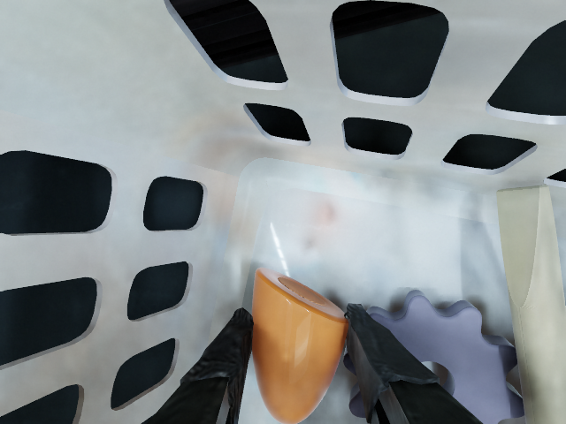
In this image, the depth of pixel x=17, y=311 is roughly 17 cm.
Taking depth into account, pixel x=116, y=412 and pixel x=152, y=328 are 2 cm apart.
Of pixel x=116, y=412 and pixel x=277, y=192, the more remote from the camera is pixel x=277, y=192.
